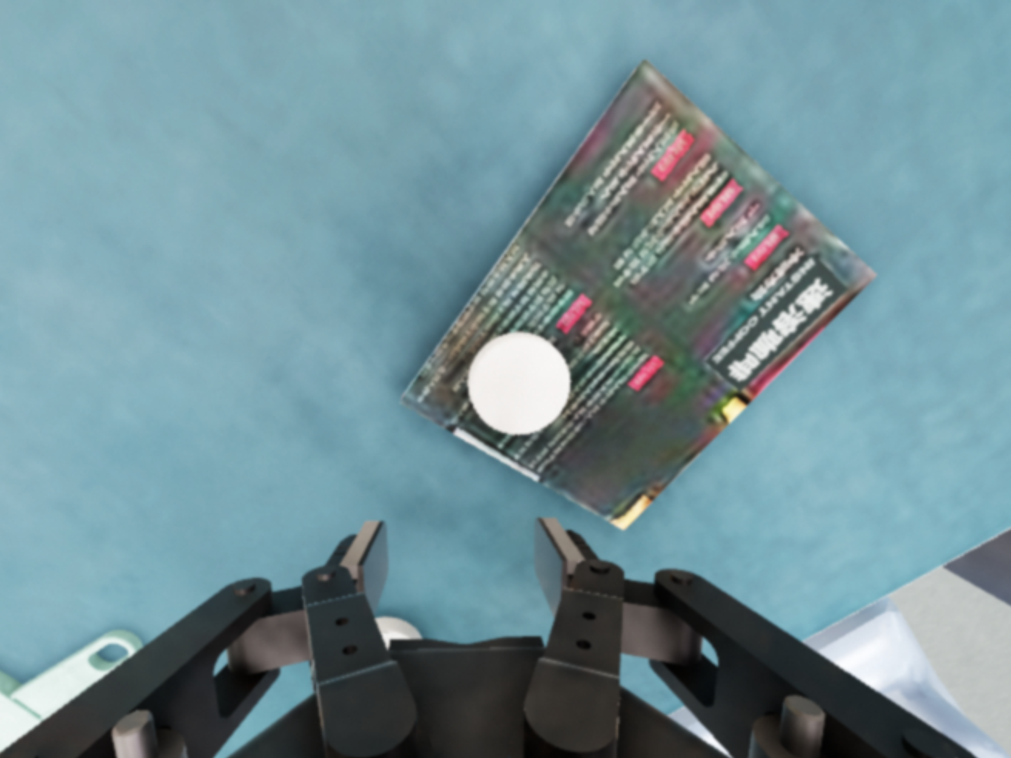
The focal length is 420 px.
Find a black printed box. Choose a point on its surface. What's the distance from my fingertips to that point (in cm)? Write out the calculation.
Where the fingertips would meet: pixel (461, 548), depth ≈ 15.2 cm
Black printed box: pixel (655, 355), depth ≈ 16.5 cm
Forward = object depth - fingertip depth = 16.5 - 15.2 = 1.3 cm
Right of the fingertips ≈ 7.7 cm
Down from the fingertips ≈ -7.2 cm
Distance = sqrt(forward^2 + right^2 + down^2) = sqrt(1.3^2 + 7.7^2 + (-7.2)^2) = 10.6 cm
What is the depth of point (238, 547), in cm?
20.7
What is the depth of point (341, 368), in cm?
17.7
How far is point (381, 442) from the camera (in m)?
0.19
